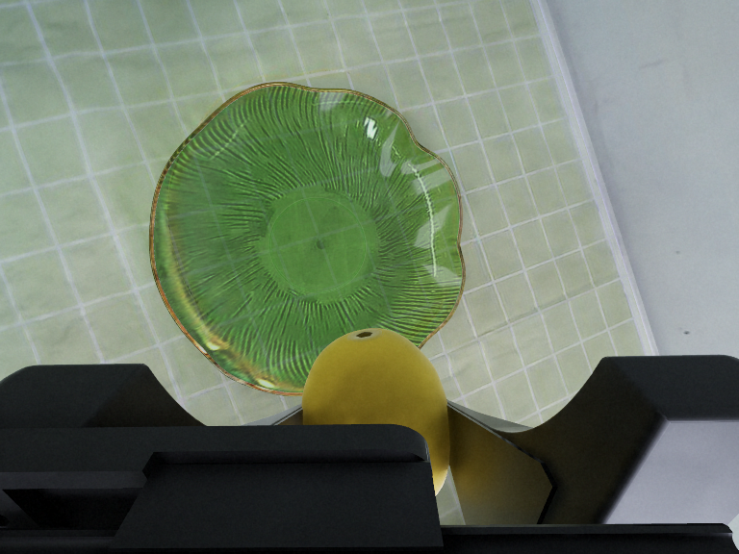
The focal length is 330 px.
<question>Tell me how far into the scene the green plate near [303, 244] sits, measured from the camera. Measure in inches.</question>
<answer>Approximately 11 in.</answer>
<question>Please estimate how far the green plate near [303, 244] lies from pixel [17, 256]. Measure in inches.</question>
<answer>About 8 in.</answer>
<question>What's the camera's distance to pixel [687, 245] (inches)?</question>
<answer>Somewhere near 12 in.</answer>
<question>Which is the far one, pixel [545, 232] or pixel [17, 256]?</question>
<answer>Pixel [545, 232] is the more distant one.</answer>
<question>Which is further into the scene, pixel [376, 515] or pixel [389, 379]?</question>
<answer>Pixel [389, 379], by depth.</answer>
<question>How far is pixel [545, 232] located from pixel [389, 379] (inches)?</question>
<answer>They're about 11 in apart.</answer>
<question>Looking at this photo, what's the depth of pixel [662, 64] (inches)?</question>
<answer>That's 11 in.</answer>
